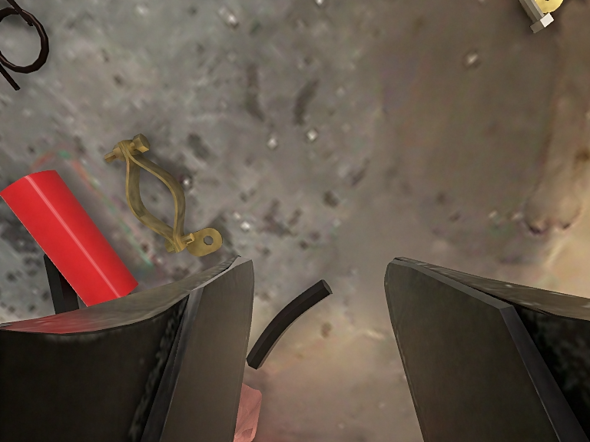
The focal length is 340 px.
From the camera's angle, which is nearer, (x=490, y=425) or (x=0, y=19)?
(x=490, y=425)

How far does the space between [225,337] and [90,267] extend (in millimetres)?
143

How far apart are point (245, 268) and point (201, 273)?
18 mm

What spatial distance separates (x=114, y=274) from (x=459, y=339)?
0.180m

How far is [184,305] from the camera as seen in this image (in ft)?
0.175

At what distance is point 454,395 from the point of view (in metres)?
0.063

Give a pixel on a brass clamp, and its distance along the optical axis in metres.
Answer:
(177,240), 0.188 metres

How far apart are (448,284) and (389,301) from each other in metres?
0.044

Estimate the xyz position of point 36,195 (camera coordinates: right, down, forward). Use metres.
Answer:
(-0.128, -0.013, 0.170)

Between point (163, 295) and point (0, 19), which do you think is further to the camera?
point (0, 19)

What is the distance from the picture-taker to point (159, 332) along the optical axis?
0.145ft

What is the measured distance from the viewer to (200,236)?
19.6cm

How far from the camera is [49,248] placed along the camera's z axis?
0.177 metres

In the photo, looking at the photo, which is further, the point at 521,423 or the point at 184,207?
the point at 184,207

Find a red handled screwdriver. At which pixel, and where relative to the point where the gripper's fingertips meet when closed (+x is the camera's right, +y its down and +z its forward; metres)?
(71, 239), offset (-0.121, 0.000, 0.072)

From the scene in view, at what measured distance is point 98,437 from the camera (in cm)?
3.1

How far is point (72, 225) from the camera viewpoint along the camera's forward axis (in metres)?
0.178

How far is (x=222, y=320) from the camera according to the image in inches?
2.63

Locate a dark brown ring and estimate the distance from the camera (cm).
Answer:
(40, 30), 17.1 cm

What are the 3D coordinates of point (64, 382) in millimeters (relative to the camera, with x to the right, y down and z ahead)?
(-18, 12, 27)
